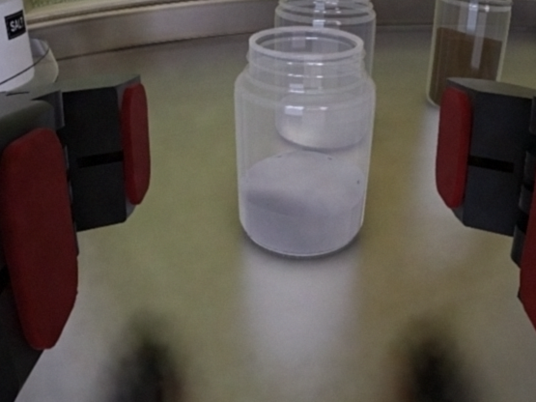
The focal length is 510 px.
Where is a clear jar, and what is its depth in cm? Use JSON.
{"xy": [316, 69], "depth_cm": 16.0}
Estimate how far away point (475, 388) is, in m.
0.145
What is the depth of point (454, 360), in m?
0.154
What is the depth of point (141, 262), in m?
0.198
